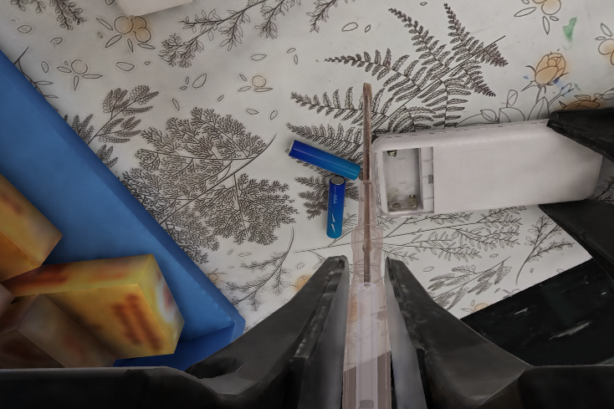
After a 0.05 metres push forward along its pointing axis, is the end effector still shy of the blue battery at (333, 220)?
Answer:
yes
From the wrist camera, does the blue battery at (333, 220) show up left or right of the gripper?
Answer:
left
